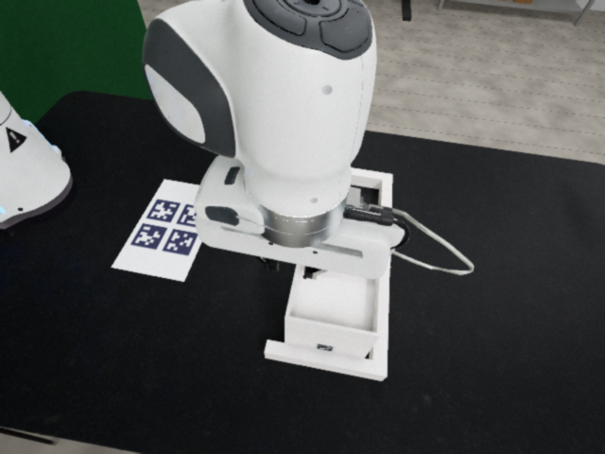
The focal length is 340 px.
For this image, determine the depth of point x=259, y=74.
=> about 17.3 cm
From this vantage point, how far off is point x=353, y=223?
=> about 30.8 cm
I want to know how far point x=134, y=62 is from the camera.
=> about 162.0 cm
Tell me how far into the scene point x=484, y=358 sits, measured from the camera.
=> about 49.4 cm
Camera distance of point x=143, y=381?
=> about 45.5 cm
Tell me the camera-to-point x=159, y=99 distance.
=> about 25.2 cm
